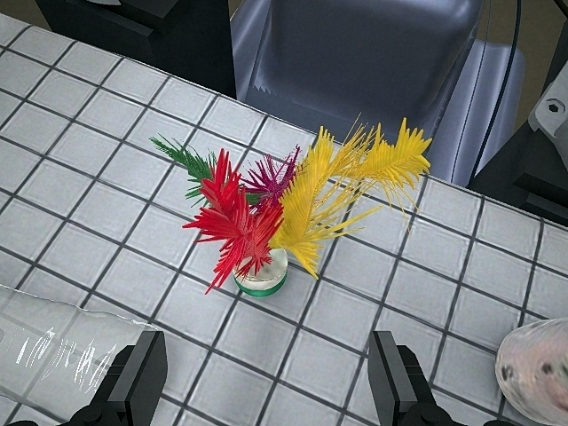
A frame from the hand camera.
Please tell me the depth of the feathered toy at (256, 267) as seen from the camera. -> Roughly 271 millimeters
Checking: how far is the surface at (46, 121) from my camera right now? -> Roughly 364 millimeters
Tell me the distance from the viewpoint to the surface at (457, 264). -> Roughly 329 millimeters
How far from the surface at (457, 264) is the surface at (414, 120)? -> Roughly 266 millimeters
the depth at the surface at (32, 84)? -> Roughly 378 millimeters
